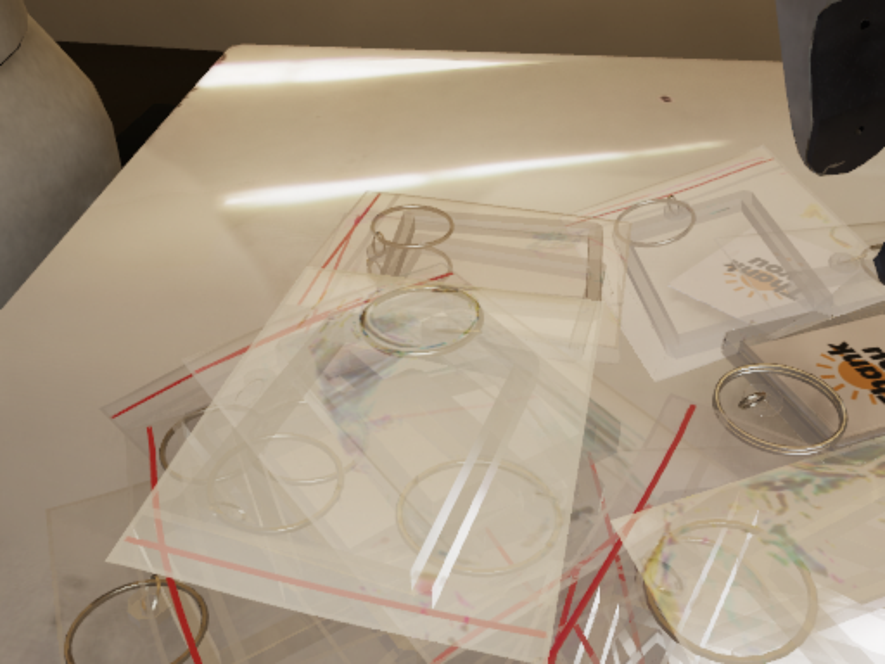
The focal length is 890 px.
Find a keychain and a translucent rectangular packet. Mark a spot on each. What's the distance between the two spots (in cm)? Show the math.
Keychain: at (806, 429), depth ~ 19.9 cm
Translucent rectangular packet: at (341, 459), depth ~ 14.8 cm
Gap in the image plane ~ 9.8 cm
Depth gap = 19.9 - 14.8 = 5.1 cm
Distance = sqrt(gap in the image plane**2 + depth gap**2) = sqrt(9.8**2 + 5.1**2) = 11.0 cm
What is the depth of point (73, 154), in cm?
44.0
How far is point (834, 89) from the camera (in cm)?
17.1
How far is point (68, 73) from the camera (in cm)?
45.2
